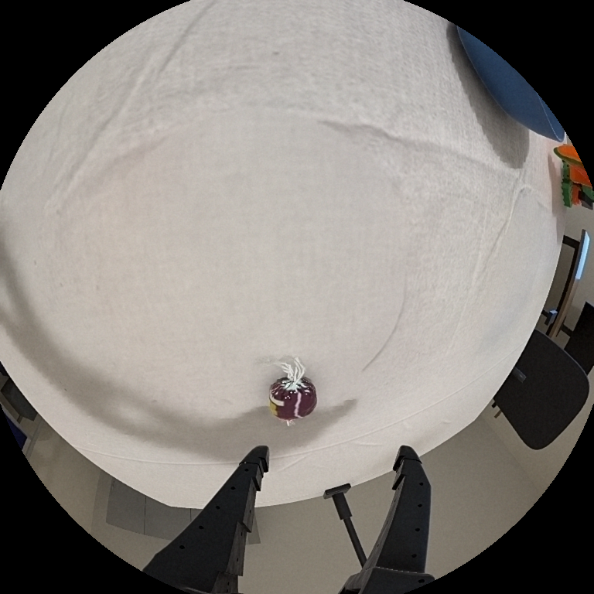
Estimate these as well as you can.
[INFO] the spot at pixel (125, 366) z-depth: 9.0 cm.
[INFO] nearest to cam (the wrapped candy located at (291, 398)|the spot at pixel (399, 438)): The wrapped candy located at (291, 398).
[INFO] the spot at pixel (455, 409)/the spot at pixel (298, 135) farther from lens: The spot at pixel (455, 409).
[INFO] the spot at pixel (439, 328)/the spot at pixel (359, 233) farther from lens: The spot at pixel (439, 328).
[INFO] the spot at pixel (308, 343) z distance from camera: 10.8 cm.
